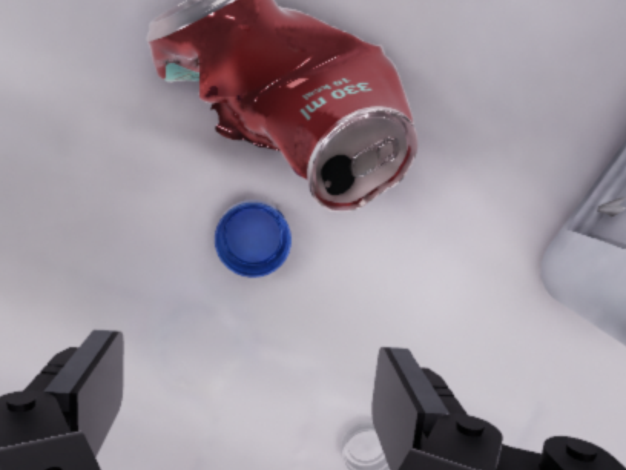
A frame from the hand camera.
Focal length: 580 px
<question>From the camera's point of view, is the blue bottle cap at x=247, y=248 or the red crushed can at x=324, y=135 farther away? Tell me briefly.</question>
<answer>My answer is the blue bottle cap.</answer>
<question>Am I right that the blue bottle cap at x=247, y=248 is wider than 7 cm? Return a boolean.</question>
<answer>False</answer>
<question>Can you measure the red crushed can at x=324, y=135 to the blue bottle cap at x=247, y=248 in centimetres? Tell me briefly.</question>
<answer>Estimated: 8.9 cm.</answer>
